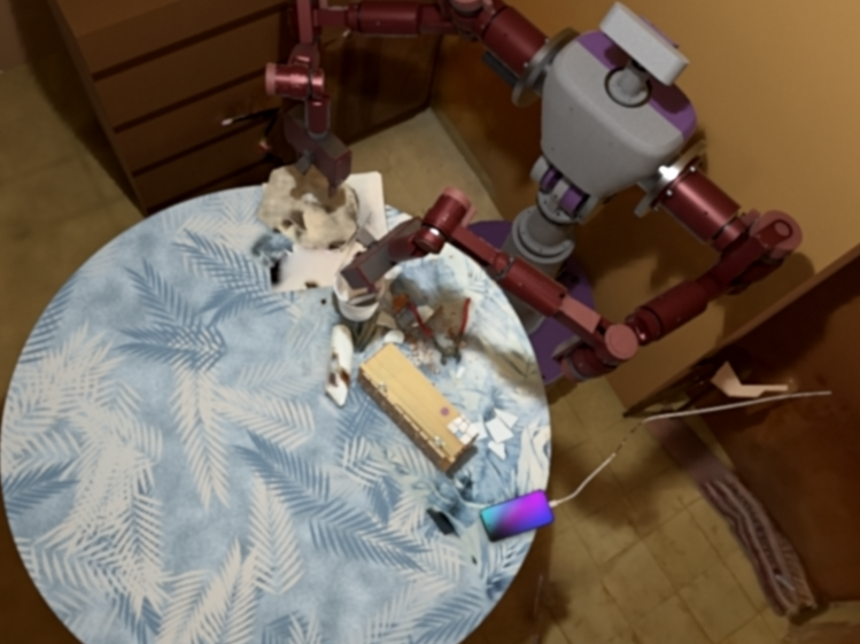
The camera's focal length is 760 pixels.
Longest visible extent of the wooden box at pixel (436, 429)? around 0.9 feet
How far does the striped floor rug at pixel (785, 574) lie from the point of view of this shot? Close to 7.9 feet.
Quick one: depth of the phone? 5.4 feet from the camera.
